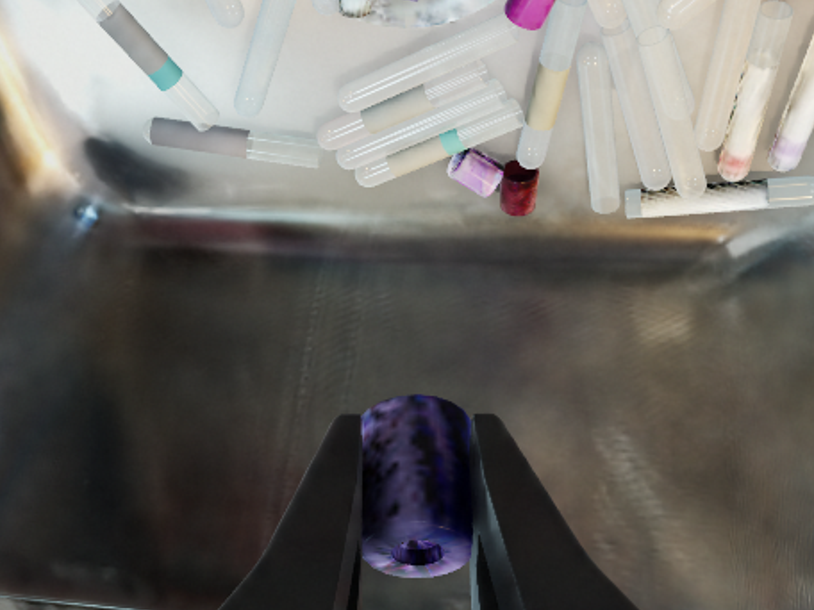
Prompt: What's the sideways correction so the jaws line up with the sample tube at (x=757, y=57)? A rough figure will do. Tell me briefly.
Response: 13cm to the right or so.

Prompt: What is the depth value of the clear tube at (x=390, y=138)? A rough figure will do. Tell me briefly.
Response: Depth: 41cm.

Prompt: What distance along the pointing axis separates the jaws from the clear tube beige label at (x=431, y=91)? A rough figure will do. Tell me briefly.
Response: Estimated 27cm.

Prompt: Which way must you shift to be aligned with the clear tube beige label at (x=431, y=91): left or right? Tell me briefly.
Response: right

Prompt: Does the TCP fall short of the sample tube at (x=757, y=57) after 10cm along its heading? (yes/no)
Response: yes

